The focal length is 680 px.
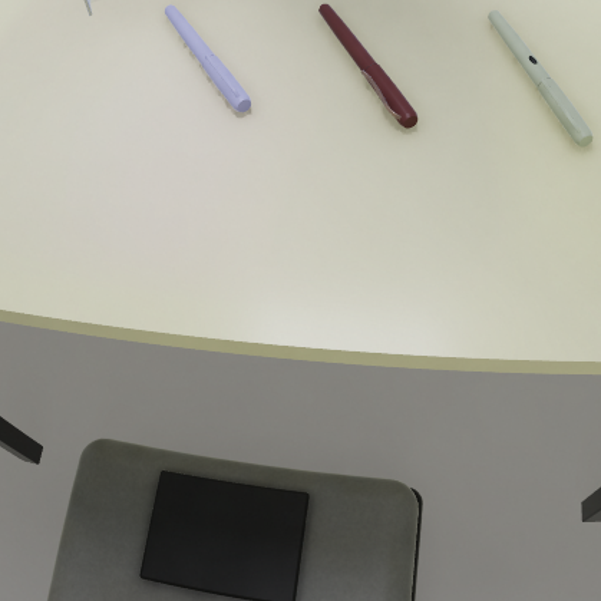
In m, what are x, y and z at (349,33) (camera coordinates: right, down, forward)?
(0.032, -0.188, 0.453)

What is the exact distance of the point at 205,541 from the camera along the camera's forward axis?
82.7 cm

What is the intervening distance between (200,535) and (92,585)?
164 millimetres

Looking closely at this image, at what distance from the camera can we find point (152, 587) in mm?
811

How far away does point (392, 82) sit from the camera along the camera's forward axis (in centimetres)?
42.4

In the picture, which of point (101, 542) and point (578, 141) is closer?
point (578, 141)

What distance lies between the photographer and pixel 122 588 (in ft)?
2.67

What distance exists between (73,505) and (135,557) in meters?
0.12

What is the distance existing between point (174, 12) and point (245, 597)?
66.1cm

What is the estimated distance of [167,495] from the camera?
861mm

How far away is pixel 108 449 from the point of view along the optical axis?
911 millimetres

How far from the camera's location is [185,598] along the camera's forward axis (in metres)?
0.80

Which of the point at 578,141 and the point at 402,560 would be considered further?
the point at 402,560

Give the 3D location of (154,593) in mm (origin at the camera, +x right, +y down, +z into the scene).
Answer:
(-192, 376, 807)

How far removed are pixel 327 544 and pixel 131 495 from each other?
265 mm

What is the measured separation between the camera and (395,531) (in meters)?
0.82
